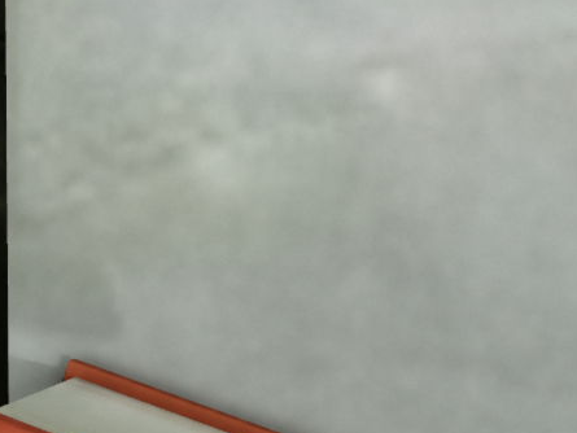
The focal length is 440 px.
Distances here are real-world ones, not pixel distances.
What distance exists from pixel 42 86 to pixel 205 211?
0.218 ft

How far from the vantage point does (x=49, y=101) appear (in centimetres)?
14.9

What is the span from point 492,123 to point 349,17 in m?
0.05

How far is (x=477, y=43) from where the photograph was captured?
0.13 m

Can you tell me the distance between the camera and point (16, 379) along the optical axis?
13.9 centimetres

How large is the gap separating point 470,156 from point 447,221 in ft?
0.06

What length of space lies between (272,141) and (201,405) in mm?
81

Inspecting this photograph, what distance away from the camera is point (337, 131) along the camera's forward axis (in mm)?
134

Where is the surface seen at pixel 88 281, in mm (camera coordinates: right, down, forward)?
(-61, 21, 139)

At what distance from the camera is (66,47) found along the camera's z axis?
15.0cm

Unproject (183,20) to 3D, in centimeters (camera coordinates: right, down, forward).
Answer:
(-3.1, -5.9, 14.6)

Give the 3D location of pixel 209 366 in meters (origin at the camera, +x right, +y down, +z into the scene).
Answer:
(-0.023, 0.045, 0.130)

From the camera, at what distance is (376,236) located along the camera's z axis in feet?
0.42

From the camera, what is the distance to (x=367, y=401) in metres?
0.12

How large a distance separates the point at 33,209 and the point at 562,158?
159mm

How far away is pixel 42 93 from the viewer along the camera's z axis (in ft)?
0.49

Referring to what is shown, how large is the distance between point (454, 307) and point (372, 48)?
0.260 feet

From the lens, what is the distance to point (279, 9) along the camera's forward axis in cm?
14.1
